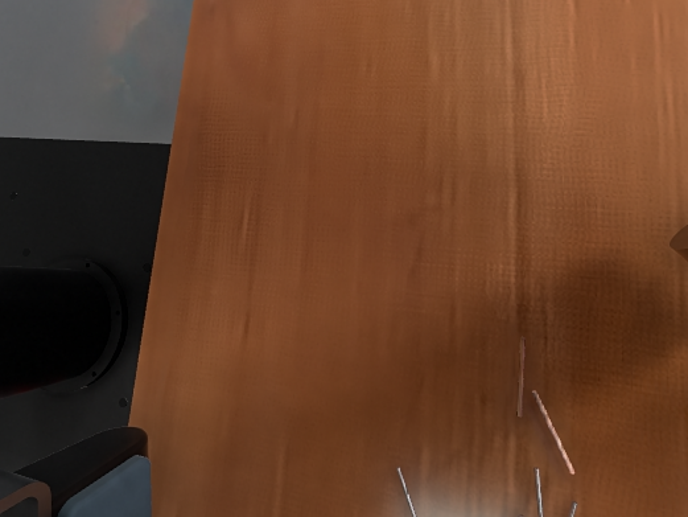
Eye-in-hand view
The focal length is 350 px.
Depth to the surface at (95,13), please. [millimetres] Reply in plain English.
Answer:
From where the picture was taken, the surface at (95,13) is about 1009 mm away.
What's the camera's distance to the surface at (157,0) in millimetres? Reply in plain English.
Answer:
Relative to the camera, the surface at (157,0) sits at a depth of 985 mm.
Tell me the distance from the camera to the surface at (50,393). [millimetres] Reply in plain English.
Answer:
The estimated depth of the surface at (50,393) from the camera is 496 mm.
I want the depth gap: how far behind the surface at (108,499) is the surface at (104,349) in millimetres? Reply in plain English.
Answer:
Along the optical axis, the surface at (104,349) is offset behind the surface at (108,499) by 410 mm.
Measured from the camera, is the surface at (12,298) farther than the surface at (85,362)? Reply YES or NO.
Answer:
NO
